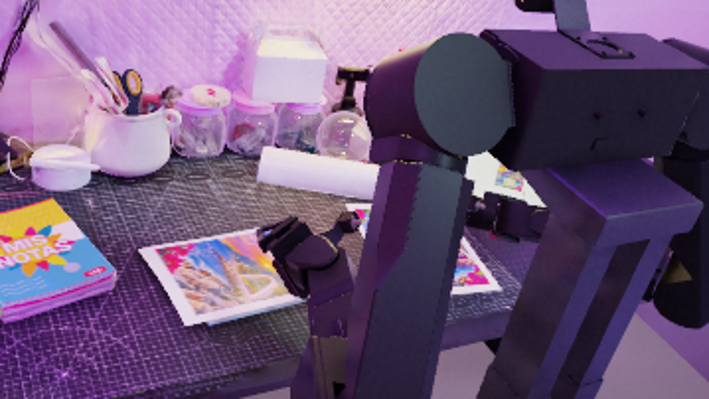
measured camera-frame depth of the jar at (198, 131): 149.3 centimetres
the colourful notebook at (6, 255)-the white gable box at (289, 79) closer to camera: The colourful notebook
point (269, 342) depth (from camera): 110.4 centimetres
